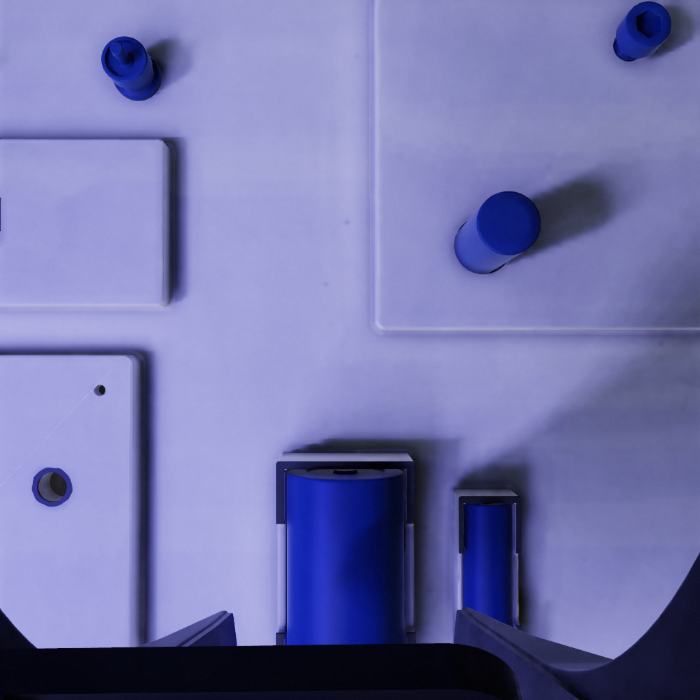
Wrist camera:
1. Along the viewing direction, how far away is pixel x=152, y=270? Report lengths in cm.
21.8
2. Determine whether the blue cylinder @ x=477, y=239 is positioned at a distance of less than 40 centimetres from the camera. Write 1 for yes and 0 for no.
1
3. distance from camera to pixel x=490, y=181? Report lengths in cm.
21.4
